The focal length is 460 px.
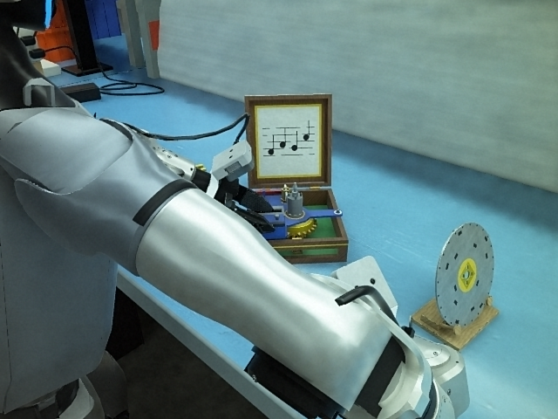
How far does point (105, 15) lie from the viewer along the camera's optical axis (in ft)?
7.050

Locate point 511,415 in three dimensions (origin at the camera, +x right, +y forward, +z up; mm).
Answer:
(248, 488, -219)

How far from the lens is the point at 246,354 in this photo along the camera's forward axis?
0.559 metres

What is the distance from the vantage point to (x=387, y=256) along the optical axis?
725mm

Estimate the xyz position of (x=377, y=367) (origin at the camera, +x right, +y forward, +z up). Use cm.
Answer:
(5.7, 26.4, -9.2)

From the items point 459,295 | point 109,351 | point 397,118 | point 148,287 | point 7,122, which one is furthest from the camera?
point 109,351

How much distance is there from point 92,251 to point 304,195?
1.825 ft

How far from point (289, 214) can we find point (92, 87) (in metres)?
0.934

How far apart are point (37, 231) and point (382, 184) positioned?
710 millimetres

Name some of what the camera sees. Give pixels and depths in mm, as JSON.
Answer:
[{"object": "disc", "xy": [469, 305], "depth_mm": 577}, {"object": "power strip", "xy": [78, 92], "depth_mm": 1350}, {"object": "grey cylinder", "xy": [294, 203], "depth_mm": 719}]

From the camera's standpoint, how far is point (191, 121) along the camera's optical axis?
1.235m

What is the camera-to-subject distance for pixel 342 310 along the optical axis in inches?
9.38

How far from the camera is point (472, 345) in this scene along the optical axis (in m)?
0.570

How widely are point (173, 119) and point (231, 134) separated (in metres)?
0.203

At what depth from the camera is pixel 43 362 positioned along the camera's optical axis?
0.395 m

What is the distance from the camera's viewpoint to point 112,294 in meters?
0.423

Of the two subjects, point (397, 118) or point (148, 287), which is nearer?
point (148, 287)

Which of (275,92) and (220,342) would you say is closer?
(220,342)
